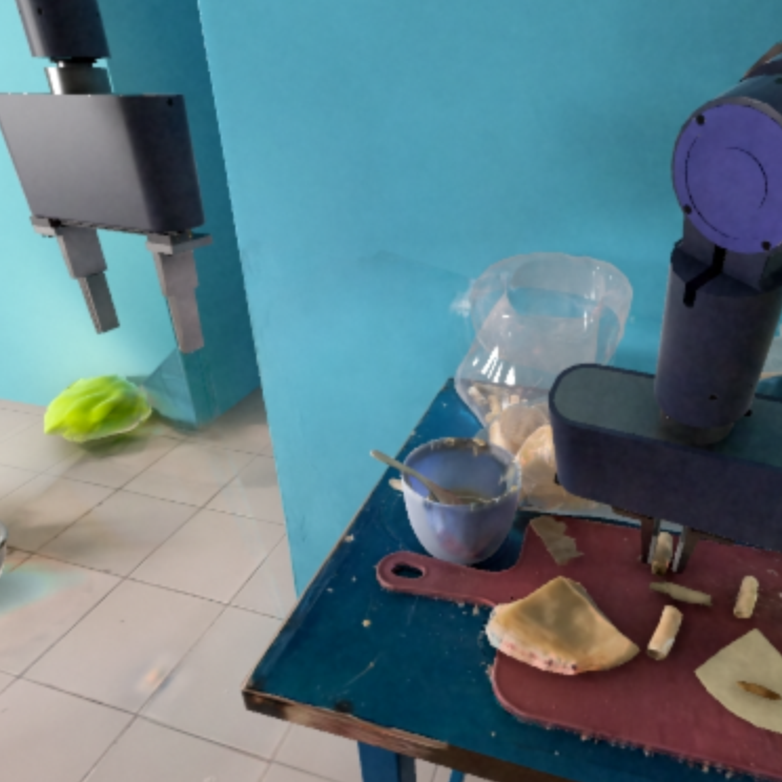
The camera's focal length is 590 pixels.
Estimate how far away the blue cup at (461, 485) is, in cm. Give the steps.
True size ≈ 10.7 cm
Edges: (461, 437), (461, 564)
Size in the image = 564 − 437 = 127 px
Distance = focal length × true size ÷ size in the image = 590 × 10.7 ÷ 127 = 49.7 cm
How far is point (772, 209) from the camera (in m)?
0.199
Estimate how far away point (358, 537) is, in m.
0.500
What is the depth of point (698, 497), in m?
0.333
